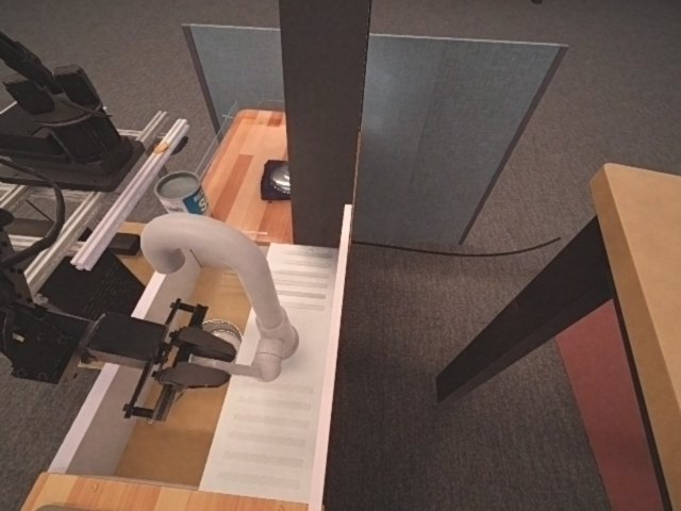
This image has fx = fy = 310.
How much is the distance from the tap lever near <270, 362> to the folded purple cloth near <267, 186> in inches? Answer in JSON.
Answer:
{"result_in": 13.2}
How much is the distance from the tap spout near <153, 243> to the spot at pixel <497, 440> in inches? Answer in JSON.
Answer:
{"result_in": 36.4}
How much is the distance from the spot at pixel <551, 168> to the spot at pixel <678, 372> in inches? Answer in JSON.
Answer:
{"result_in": 62.0}
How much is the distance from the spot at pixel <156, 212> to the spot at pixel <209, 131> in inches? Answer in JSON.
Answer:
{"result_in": 22.7}
